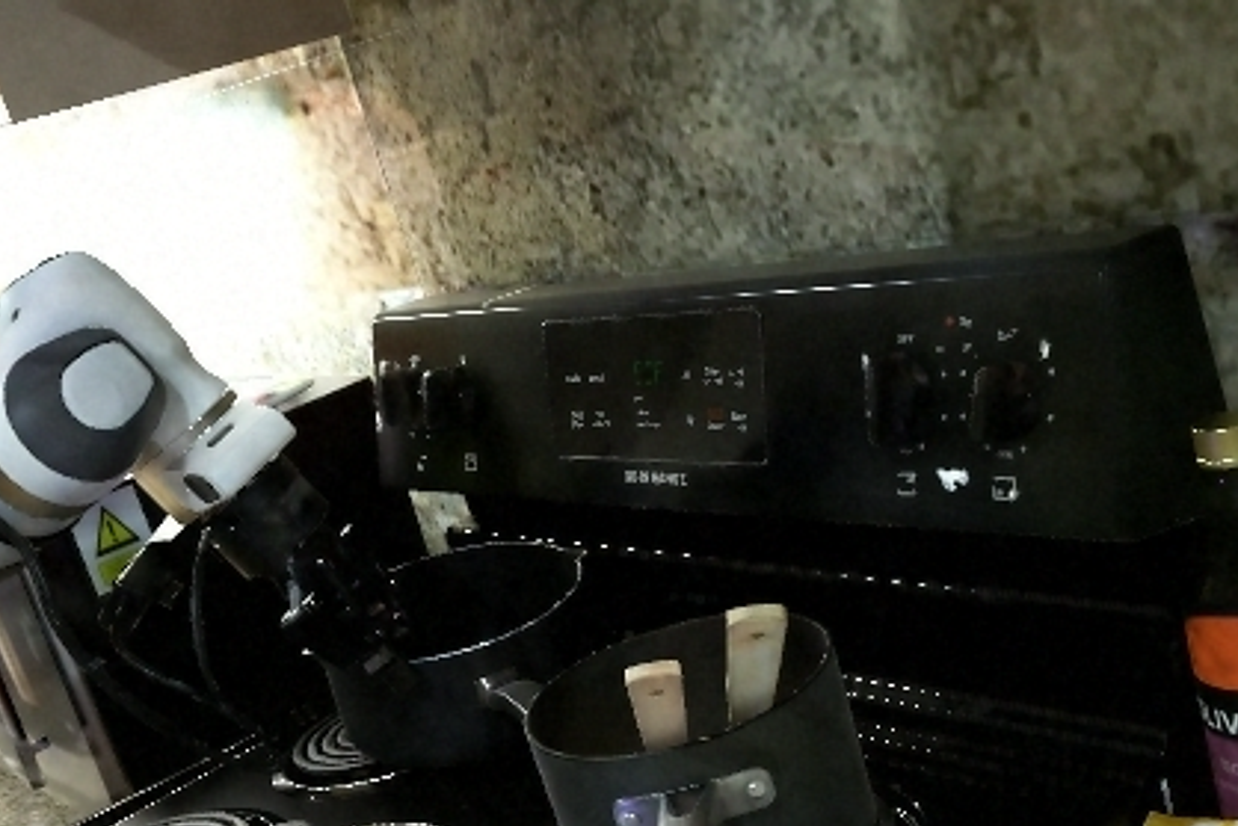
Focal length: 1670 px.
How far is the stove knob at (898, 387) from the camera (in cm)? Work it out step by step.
Real size ≈ 5.6 cm
Edges: (898, 349), (898, 447)
Size in the image = 447 - 349 = 98 px
Distance from the camera = focal length · real size / size in the image = 1670 · 5.6 / 98 = 95.4 cm
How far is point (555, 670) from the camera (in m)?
1.192
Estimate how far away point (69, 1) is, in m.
1.254
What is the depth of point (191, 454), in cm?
104.7
